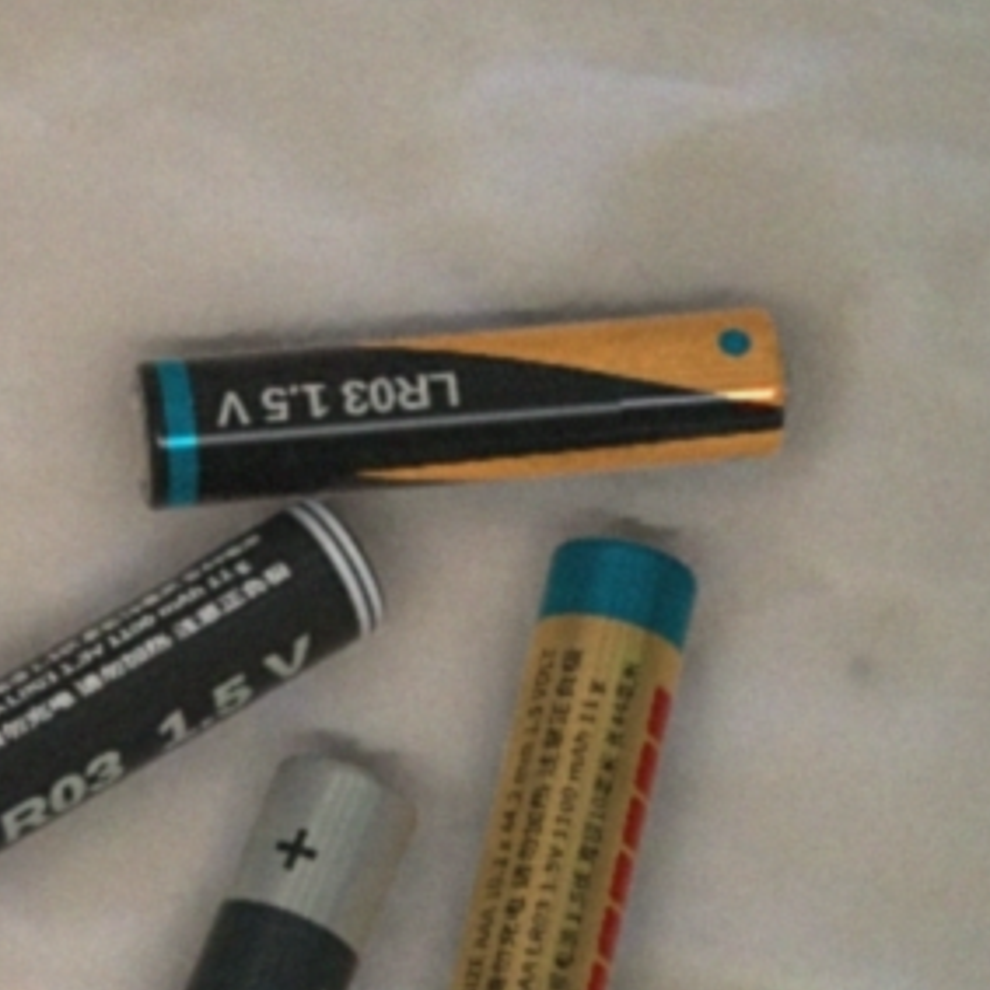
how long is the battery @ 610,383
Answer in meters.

My estimate is 0.044 m.

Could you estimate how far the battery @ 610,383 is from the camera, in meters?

0.573 m from the camera.

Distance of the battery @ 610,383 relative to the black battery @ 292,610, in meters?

Approximately 0.027 m.

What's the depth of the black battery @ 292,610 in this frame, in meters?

About 0.566 m from the camera.

